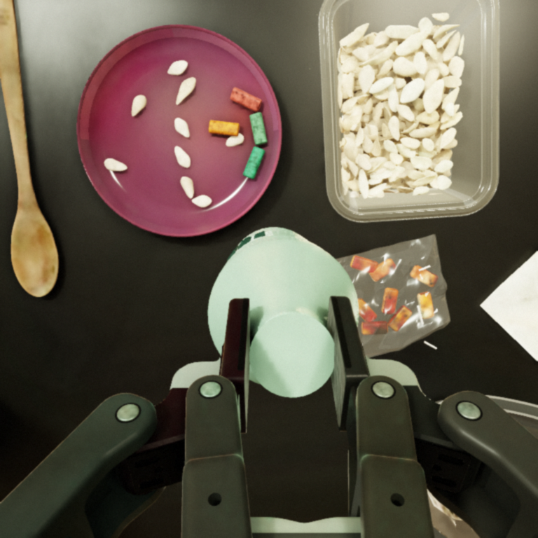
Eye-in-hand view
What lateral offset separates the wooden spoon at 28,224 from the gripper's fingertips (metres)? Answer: Left 0.242 m.
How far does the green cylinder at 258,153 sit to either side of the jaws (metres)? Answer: Left 0.016 m.
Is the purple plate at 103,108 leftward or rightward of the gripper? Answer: Left.
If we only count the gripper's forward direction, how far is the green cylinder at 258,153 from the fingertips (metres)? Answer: 0.301 m.
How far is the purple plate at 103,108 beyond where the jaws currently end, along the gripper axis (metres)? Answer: 0.327 m.
